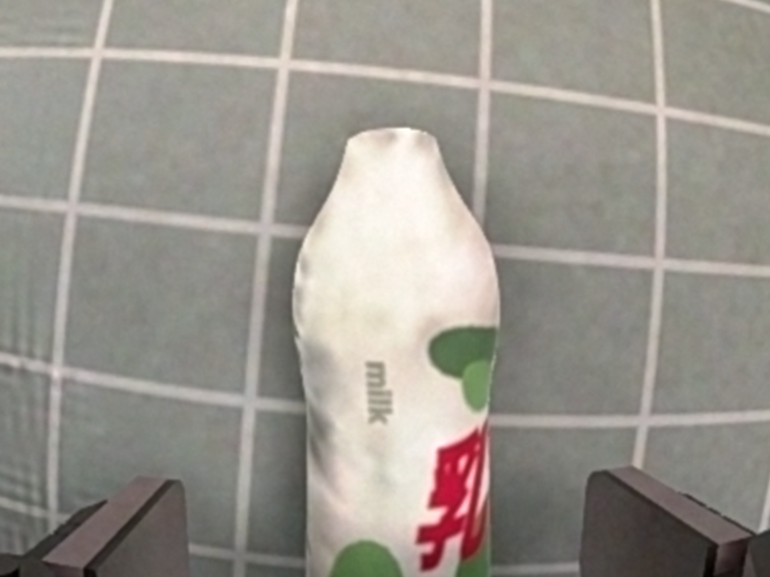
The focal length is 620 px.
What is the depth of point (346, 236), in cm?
10.2
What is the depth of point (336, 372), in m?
0.099
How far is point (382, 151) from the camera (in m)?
0.109
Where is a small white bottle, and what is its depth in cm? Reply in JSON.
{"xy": [431, 332], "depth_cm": 9.6}
